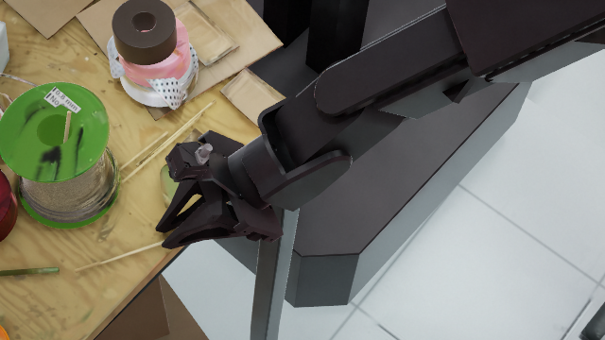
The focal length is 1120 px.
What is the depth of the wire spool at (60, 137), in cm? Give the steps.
Physical size: about 14.2 cm
Opposite edges: (60, 82), (60, 228)
Apparent size = 228 - 82 = 146 px
Distance from the camera = focal length * physical size / apparent size = 1120 * 14.2 / 146 = 108.9 cm
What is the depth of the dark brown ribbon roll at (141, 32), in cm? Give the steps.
Physical size: about 6.0 cm
Opposite edges: (112, 32), (176, 32)
Apparent size = 176 - 112 = 64 px
Distance from the camera = focal length * physical size / apparent size = 1120 * 6.0 / 64 = 105.0 cm
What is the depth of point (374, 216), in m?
1.701
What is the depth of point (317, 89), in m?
0.939
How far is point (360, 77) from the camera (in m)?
0.911
